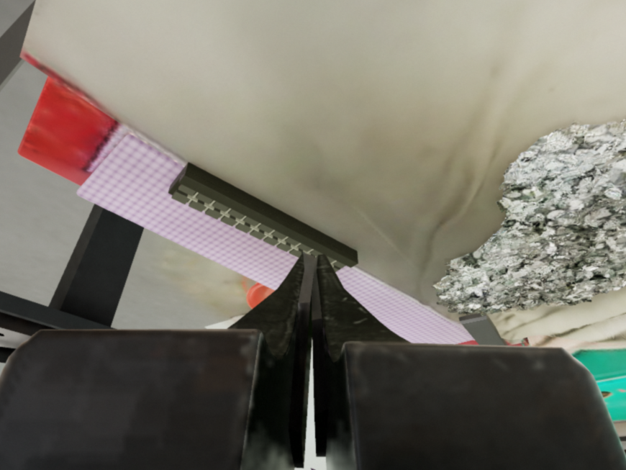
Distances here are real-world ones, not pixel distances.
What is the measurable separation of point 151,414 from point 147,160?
14.5 cm

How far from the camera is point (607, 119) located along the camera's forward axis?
0.452ft

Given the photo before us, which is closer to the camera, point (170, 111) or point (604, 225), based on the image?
point (170, 111)

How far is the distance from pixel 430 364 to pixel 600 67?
0.134 meters

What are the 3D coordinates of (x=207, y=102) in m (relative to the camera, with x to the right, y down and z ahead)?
(-0.036, -0.045, 0.136)

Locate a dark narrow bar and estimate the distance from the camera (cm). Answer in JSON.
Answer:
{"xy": [220, 196], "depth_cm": 16.2}

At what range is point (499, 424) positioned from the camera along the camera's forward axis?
0.029 meters

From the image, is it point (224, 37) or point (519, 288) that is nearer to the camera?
point (224, 37)

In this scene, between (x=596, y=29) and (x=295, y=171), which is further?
(x=295, y=171)

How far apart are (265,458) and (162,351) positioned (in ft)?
0.063

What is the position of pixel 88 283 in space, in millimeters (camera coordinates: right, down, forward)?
(-193, 42, 343)

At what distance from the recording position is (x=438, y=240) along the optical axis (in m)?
0.194

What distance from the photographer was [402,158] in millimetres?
154

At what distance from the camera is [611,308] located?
0.744ft

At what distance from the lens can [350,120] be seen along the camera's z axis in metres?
0.141

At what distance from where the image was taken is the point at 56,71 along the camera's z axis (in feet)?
0.420

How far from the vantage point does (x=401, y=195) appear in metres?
0.171
